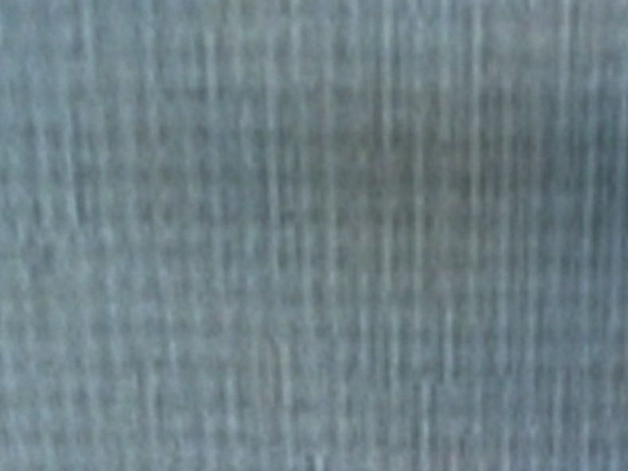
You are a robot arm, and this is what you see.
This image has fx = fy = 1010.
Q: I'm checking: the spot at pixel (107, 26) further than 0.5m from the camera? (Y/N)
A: N.
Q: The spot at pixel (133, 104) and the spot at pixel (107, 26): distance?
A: ~0.022m
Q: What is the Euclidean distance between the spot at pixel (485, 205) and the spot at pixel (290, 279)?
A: Looks like 0.058m.
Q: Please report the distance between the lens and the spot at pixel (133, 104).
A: Roughly 0.272m from the viewpoint.
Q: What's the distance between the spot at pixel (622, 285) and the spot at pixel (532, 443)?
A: I'd say 0.054m.
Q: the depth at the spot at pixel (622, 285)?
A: It's roughly 0.287m from the lens.
